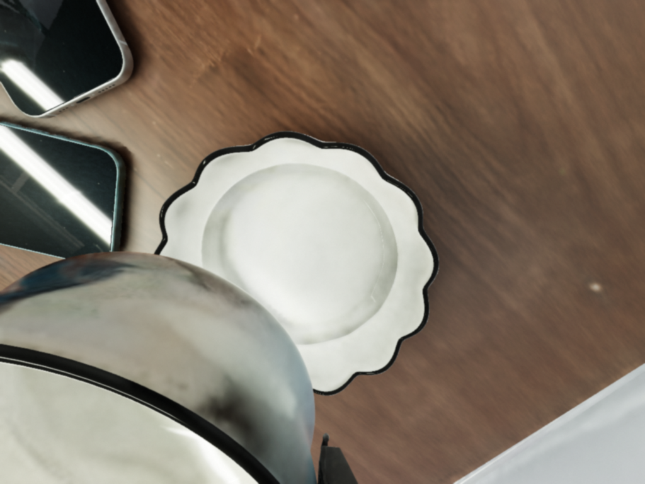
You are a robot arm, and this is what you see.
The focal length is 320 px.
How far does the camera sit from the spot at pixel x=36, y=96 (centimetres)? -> 16.8 centimetres
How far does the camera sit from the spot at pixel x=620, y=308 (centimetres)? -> 20.9 centimetres
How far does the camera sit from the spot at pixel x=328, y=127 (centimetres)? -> 17.8 centimetres
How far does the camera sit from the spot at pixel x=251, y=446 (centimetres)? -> 5.2 centimetres
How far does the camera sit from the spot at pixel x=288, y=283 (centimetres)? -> 20.2 centimetres
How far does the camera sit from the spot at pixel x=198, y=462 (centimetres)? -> 12.2 centimetres
